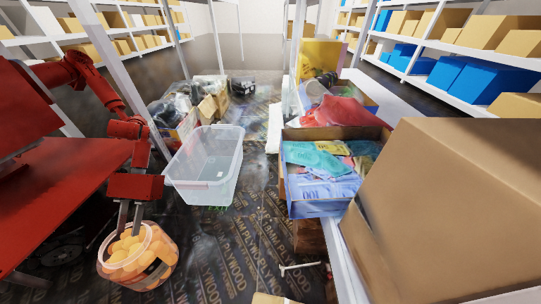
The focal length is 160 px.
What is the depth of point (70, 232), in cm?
59.5
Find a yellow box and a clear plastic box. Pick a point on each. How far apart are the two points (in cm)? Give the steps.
Yellow box: pixel (323, 54), depth ≈ 74.1 cm
Clear plastic box: pixel (202, 156), depth ≈ 98.5 cm
Gap in the image plane ≈ 80.2 cm
Depth gap = 98.5 - 74.1 = 24.4 cm
Distance = √(gap in the image plane² + depth gap²) = √(80.2² + 24.4²) = 83.8 cm
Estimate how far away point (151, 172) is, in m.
0.981
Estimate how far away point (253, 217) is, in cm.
76.9
